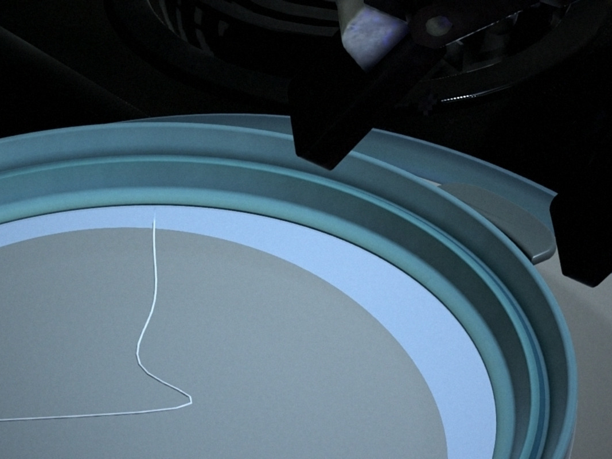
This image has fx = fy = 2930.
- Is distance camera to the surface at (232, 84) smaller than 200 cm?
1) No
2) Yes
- 2
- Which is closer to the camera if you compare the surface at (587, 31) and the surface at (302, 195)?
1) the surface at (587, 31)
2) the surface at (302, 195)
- 2
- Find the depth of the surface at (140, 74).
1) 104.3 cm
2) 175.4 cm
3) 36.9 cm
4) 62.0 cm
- 1
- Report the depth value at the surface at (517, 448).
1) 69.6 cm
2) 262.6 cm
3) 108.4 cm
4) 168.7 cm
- 1
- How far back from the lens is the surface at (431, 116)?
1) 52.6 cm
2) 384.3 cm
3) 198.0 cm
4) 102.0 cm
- 4
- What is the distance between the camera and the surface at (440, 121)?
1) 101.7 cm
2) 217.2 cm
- 1
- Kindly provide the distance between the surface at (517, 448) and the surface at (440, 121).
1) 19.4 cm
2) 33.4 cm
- 2
